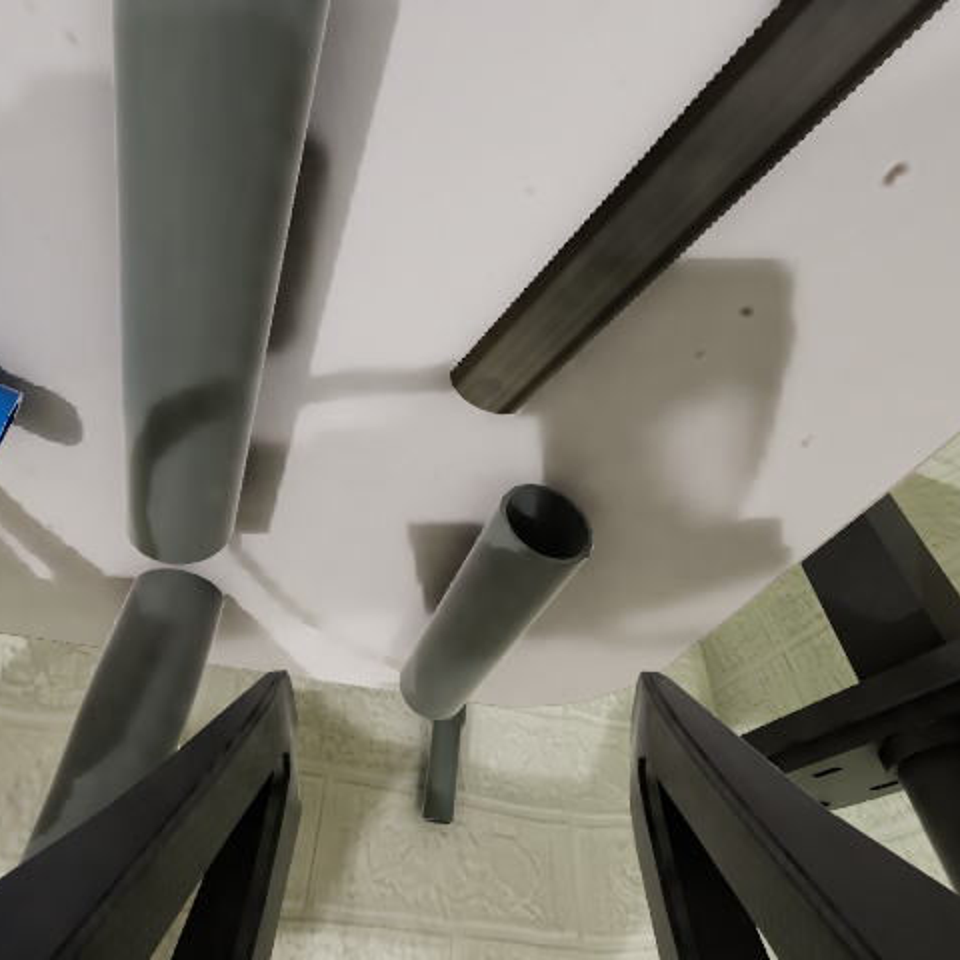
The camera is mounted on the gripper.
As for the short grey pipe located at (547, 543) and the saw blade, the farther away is the short grey pipe.
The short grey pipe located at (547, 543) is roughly 2.5 centimeters across.
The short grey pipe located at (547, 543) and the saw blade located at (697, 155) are 10.3 centimeters apart.
